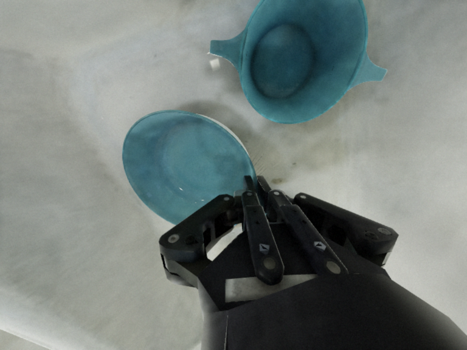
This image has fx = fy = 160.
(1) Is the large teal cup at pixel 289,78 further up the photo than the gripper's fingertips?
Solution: Yes
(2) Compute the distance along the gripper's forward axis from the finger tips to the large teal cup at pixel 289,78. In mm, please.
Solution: Around 57 mm
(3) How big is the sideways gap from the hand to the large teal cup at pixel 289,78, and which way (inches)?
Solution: 1.9 in to the right
